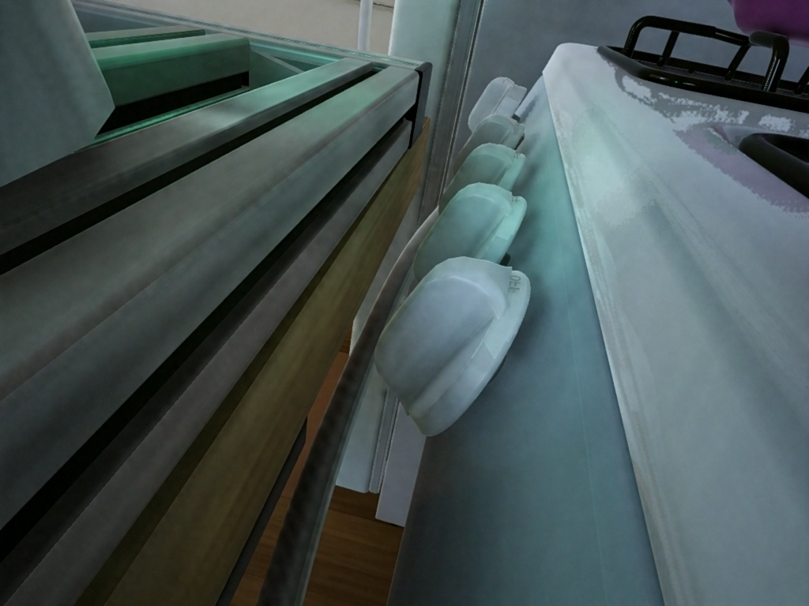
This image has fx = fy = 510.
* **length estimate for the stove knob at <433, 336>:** 5.1 cm.
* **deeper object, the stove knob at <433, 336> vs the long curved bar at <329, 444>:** The long curved bar.
